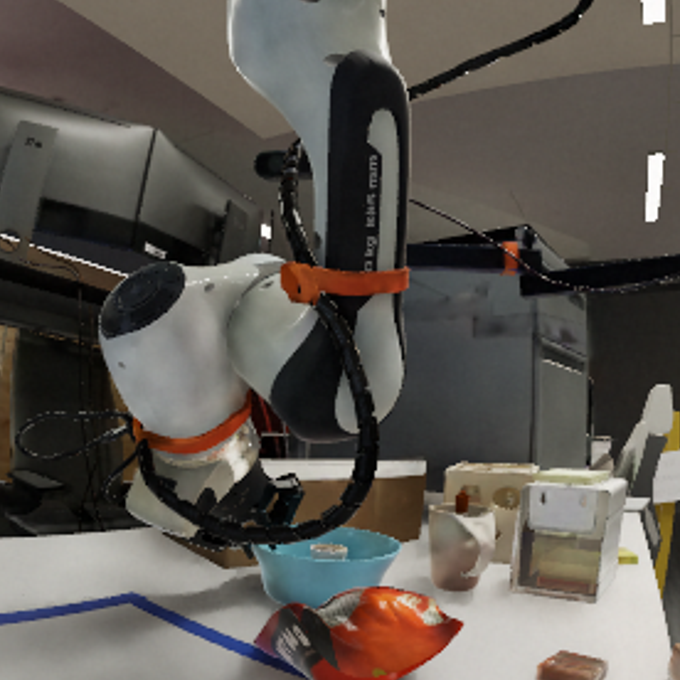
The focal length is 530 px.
**Question:** Depth estimate for point (375, 80), please. (Unit: cm)
**Answer:** Relative to the camera, point (375, 80) sits at a depth of 27.8cm.

**Question:** Depth estimate for the plastic box seen at (553, 523), please. (Unit: cm)
**Answer:** Relative to the camera, the plastic box seen at (553, 523) sits at a depth of 57.3cm.

**Question:** Depth estimate for the small brown packet seen at (570, 671), please. (Unit: cm)
**Answer:** Relative to the camera, the small brown packet seen at (570, 671) sits at a depth of 33.6cm.

**Question:** Depth estimate for point (395, 676), please. (Unit: cm)
**Answer:** Relative to the camera, point (395, 676) sits at a depth of 33.6cm.

**Question:** Depth estimate for the red snack bag seen at (380, 649), please. (Unit: cm)
**Answer:** Relative to the camera, the red snack bag seen at (380, 649) sits at a depth of 34.2cm.

**Question:** Depth estimate for point (269, 299), please. (Unit: cm)
**Answer:** Relative to the camera, point (269, 299) sits at a depth of 36.6cm.

**Question:** Point (595, 617): more than 90cm from the lens or not?
**Answer:** No

**Question:** Work out how far point (388, 627) is from the camera's viewpoint. (Unit: cm)
**Answer:** The z-distance from the camera to point (388, 627) is 34.9cm.

